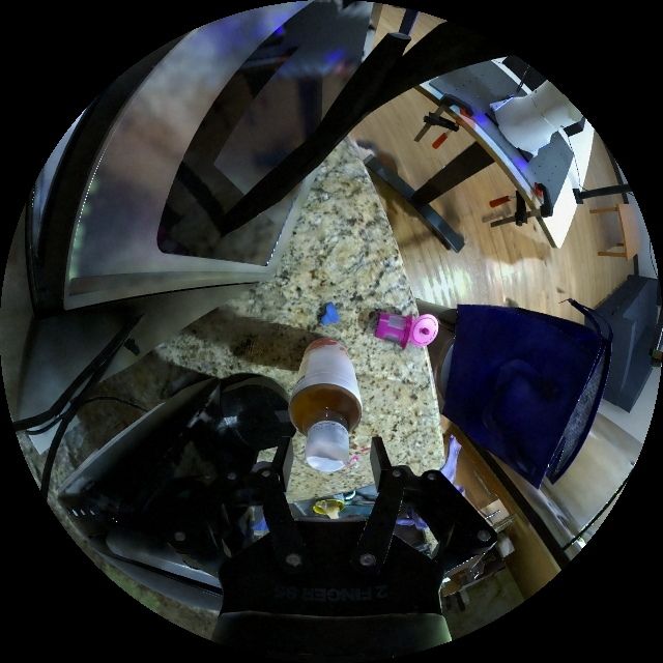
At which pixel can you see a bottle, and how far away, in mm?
(316,403), 169 mm

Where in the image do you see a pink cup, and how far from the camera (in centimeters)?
[424, 334], 32.2 centimeters

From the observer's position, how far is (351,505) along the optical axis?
555mm

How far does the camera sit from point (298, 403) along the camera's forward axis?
7.01 inches

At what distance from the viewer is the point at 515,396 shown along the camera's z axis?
0.329 meters

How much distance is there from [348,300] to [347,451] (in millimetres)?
221

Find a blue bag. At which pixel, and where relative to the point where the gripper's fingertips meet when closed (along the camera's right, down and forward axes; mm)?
(497, 356), offset (341, -30, 229)

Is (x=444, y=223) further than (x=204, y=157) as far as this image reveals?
Yes

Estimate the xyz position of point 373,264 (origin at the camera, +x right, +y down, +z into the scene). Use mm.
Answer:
(59, -94, 308)

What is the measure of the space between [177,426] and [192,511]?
0.178 m

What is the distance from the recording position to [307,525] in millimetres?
72

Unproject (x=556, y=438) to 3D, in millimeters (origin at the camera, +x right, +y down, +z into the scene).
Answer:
(382, 182, 221)

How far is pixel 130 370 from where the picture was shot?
337 mm

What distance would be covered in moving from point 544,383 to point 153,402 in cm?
72.2

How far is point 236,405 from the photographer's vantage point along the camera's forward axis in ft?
1.042

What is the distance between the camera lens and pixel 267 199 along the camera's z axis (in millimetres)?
89

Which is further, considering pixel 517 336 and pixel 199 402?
pixel 517 336

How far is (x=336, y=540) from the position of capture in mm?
65

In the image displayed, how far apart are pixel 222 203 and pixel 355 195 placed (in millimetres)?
248
